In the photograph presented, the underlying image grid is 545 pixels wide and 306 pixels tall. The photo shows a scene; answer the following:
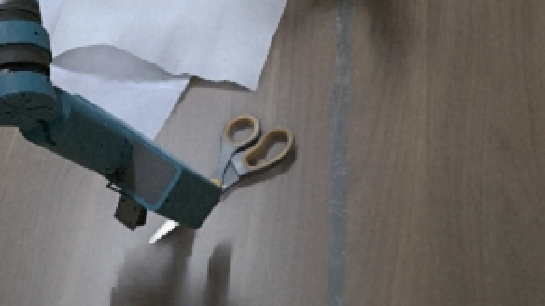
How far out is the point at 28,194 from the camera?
1091 millimetres

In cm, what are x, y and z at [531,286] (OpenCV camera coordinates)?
(24.5, 12.6, 99.4)

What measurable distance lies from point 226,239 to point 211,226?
0.023 m

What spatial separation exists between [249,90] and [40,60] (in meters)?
0.449

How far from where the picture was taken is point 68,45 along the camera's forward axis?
1.203 m

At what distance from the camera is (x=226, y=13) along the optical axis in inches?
49.00

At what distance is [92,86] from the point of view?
3.901ft

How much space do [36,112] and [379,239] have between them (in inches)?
16.14

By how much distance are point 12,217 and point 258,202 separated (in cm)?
26.0

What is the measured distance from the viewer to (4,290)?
1.014m

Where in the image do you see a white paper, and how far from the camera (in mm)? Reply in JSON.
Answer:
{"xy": [211, 32], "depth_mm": 1229}

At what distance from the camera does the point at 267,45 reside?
1217mm

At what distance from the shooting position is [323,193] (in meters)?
1.077

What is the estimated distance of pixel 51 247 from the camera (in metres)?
1.046

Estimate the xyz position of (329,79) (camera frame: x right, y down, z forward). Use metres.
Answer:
(0.065, -0.085, 1.184)
